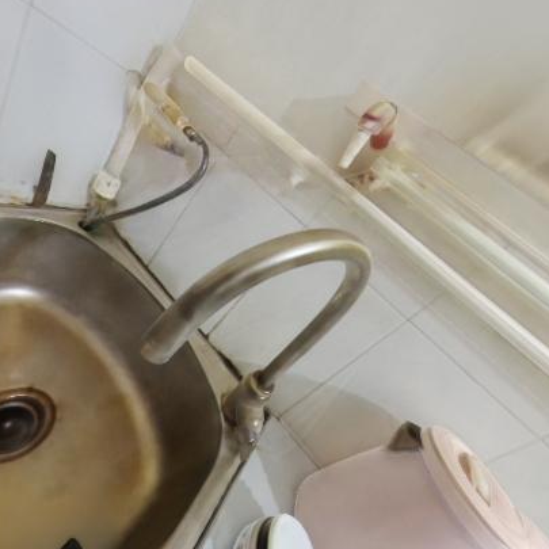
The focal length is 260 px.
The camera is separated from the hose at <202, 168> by 393 mm.
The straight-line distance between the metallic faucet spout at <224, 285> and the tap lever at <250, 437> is 313 mm.
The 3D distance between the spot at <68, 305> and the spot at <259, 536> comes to 554 mm.
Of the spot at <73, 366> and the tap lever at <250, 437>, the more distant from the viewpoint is the spot at <73, 366>.
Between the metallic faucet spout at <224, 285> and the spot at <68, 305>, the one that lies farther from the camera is the spot at <68, 305>.
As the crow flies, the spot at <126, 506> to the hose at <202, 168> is 549 mm.
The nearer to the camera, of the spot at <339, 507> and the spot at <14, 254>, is the spot at <339, 507>.
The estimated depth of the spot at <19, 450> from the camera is 359 mm.
